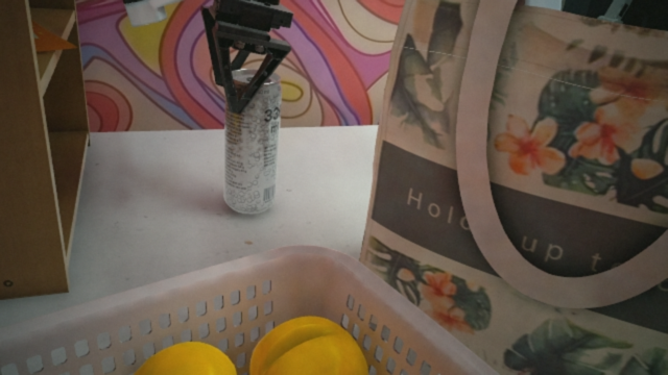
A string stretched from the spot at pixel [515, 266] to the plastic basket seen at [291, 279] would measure 0.14 metres.
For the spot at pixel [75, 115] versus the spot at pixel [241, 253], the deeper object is the spot at pixel [75, 115].
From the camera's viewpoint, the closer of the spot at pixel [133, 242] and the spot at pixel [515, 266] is the spot at pixel [515, 266].
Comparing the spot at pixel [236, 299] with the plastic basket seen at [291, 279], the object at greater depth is the spot at pixel [236, 299].
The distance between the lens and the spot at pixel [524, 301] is 0.35 metres.
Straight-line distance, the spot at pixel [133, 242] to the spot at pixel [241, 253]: 0.10 metres.
